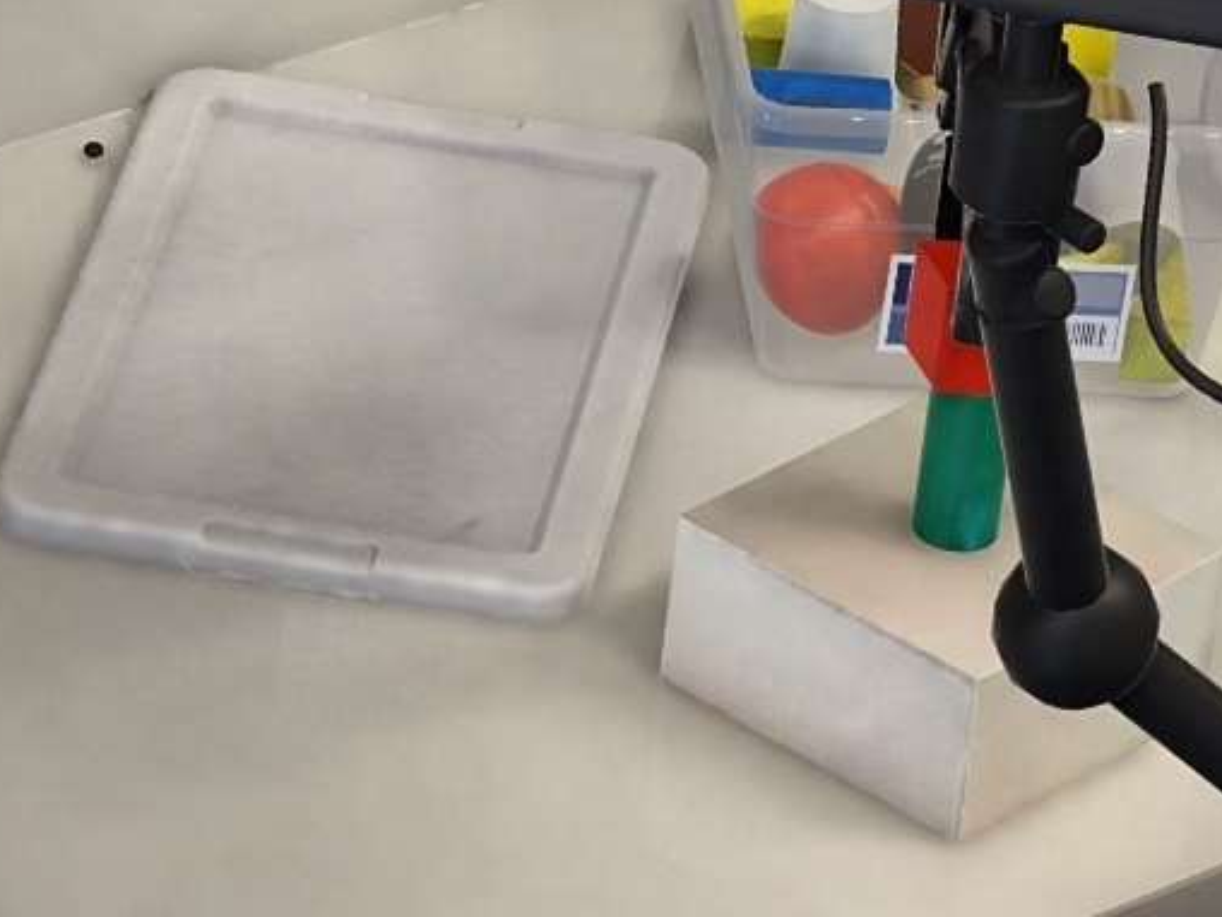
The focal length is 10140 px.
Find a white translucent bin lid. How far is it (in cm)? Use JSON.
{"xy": [241, 347], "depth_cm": 353.5}
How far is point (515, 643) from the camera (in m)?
3.401
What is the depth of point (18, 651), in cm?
335.5
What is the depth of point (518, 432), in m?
3.509
